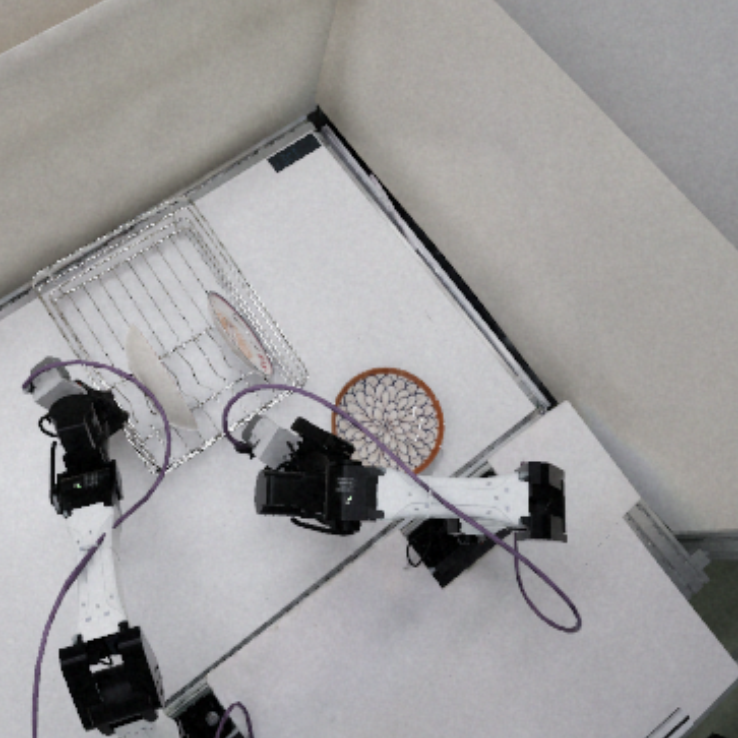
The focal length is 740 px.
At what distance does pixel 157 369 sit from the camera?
109.0cm

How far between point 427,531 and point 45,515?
25.80 inches

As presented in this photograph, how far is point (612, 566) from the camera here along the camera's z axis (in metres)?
1.364

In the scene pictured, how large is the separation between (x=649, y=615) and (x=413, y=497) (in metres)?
0.702

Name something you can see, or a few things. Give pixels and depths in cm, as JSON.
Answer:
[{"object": "patterned plate", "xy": [238, 336], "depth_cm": 127.6}]

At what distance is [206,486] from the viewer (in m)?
1.268

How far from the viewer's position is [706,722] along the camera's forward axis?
6.904 feet

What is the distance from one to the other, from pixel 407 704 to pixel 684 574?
1.835ft

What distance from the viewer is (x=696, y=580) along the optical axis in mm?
1391

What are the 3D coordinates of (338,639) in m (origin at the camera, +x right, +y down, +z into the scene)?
(-0.052, 0.454, 1.243)

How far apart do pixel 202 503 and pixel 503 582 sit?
0.544 m

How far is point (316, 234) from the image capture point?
141.9 cm

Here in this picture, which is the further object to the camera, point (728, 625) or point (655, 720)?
point (728, 625)

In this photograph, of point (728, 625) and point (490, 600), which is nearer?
point (490, 600)

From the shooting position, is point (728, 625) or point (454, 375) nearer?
point (454, 375)

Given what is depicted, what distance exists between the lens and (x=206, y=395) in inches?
51.43

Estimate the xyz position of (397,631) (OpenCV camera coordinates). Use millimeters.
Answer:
(47, 445, 1264)

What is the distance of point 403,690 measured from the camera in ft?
4.076
